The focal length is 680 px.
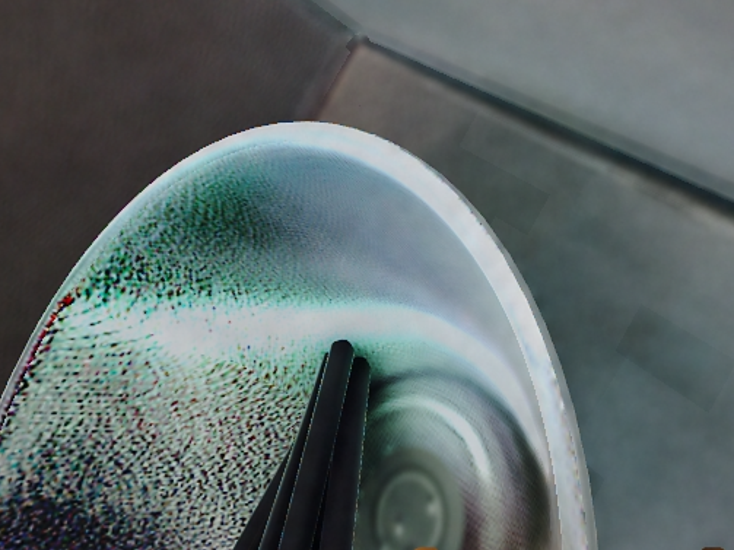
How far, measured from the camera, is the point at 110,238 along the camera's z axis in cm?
23.2

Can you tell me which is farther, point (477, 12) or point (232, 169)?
point (232, 169)

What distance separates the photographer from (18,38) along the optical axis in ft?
0.823

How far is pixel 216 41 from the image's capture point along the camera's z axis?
0.283 m

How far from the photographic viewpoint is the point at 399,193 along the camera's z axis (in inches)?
6.52

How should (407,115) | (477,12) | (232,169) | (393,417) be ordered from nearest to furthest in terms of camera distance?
(477,12), (232,169), (393,417), (407,115)

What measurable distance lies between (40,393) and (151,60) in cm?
12.2

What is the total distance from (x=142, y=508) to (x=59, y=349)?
0.059 m

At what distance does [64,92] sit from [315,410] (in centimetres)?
14.7

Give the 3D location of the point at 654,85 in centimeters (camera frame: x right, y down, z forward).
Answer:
(6.2, -4.1, 13.3)

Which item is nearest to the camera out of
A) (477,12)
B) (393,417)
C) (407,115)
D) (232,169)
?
(477,12)

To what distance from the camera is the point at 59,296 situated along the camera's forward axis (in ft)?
0.792

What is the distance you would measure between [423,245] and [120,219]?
0.329ft

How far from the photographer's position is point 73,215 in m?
0.291

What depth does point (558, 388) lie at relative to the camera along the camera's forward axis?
116mm

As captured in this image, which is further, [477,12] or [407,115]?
[407,115]

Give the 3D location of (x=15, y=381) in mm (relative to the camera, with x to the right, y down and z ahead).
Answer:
(-104, 30, 246)

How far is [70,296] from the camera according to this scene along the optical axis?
24.0 cm

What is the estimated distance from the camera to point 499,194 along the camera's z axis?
0.783 ft

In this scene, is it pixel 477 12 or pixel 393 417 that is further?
pixel 393 417

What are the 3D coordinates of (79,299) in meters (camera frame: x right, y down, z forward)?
(-0.086, 0.005, 0.241)

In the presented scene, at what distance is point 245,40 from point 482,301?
17.6cm

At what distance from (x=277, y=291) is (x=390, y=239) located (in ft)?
0.191
